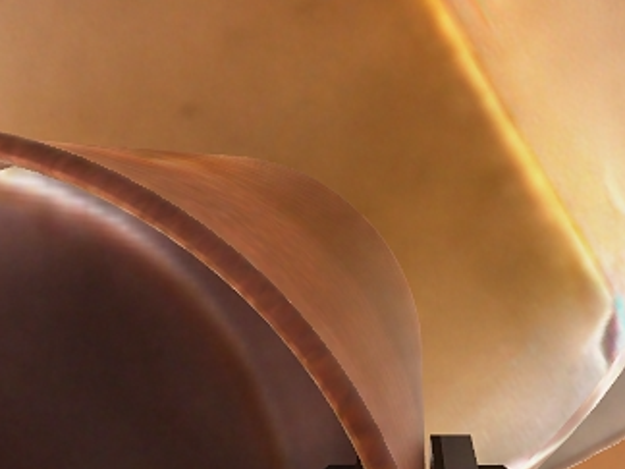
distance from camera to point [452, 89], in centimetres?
About 30.9 cm.
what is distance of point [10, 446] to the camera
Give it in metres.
Estimated at 0.160 m.
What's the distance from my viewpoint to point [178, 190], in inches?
Depth: 4.3 in.
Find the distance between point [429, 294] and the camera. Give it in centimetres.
Around 32.0 cm.
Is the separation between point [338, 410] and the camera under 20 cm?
Yes
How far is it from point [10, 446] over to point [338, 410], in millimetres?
About 93 mm apart.
